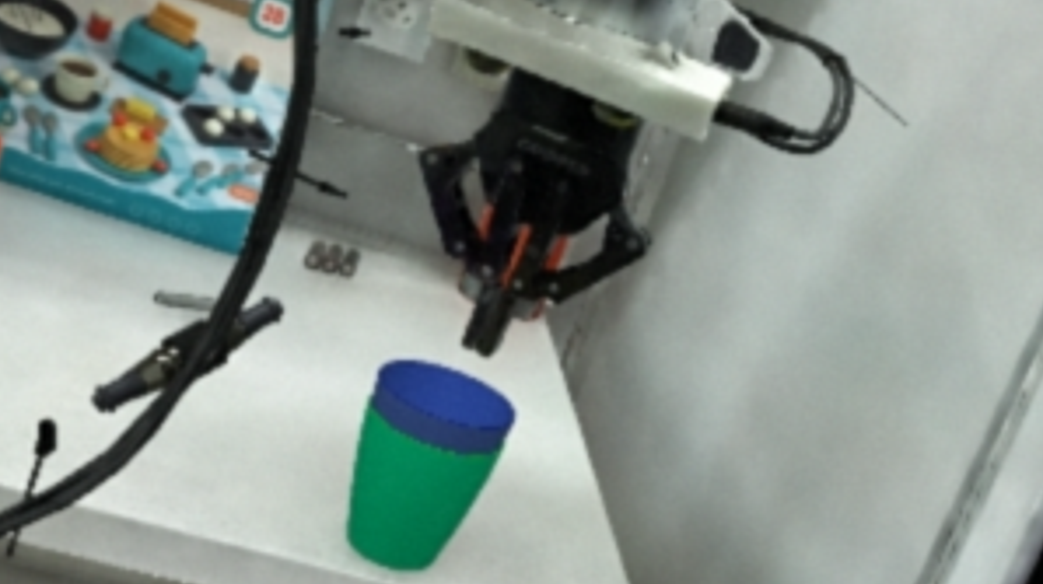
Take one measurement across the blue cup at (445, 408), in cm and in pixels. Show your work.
Actual span: about 7.4 cm
Edge pixels: (375, 385), (510, 430)
Apparent span = sqrt((510 - 375)^2 + (430 - 385)^2) = 142 px
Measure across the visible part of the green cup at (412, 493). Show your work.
Actual span: about 6.4 cm
Edge pixels: (353, 469), (464, 514)
Apparent span = sqrt((464 - 353)^2 + (514 - 469)^2) = 120 px
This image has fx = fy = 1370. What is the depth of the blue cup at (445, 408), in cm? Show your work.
Depth = focal length * actual span / apparent span = 1370 * 7.4 / 142 = 71.4 cm
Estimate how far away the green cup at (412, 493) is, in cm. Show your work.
Depth = focal length * actual span / apparent span = 1370 * 6.4 / 120 = 73.1 cm
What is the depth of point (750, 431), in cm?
91.2
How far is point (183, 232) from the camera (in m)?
1.105
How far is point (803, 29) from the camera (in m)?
1.058
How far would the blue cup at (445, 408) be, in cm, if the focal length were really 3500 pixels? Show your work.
Depth = focal length * actual span / apparent span = 3500 * 7.4 / 142 = 182.4 cm
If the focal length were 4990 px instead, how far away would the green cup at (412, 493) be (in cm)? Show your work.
Depth = focal length * actual span / apparent span = 4990 * 6.4 / 120 = 266.1 cm
